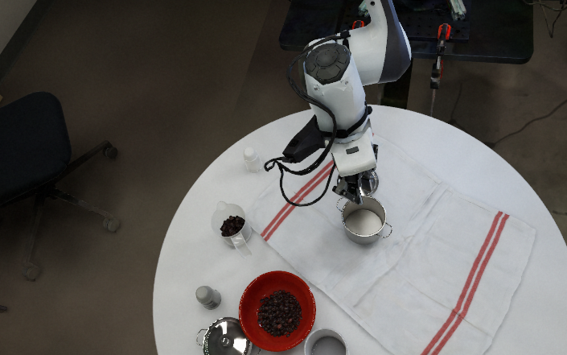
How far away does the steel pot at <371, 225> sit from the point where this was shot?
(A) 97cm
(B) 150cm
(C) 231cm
(A)
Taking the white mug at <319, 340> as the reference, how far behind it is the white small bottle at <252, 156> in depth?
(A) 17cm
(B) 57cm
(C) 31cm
(A)
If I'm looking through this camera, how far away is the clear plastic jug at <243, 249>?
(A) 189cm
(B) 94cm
(B)
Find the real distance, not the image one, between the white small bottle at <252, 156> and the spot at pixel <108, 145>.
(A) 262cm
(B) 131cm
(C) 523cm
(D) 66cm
(B)
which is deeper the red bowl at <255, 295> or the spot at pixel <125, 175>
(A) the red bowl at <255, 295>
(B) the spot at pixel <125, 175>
(B)
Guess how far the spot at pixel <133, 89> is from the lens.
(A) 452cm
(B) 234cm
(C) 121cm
(B)
